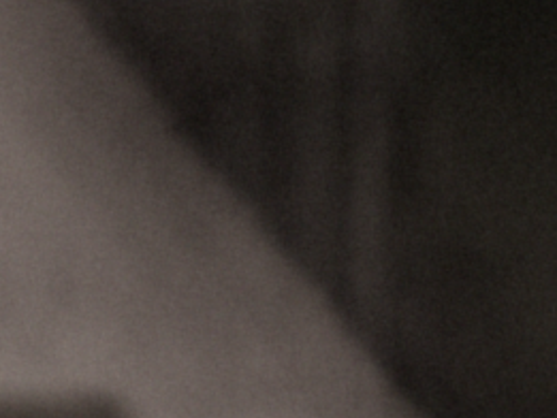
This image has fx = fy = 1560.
estimated depth of the spot at pixel (534, 124) (millimeters): 107
camera-to-spot at pixel (276, 105) distance (millimeters): 104
the spot at pixel (526, 199) camera range (millimeters): 110
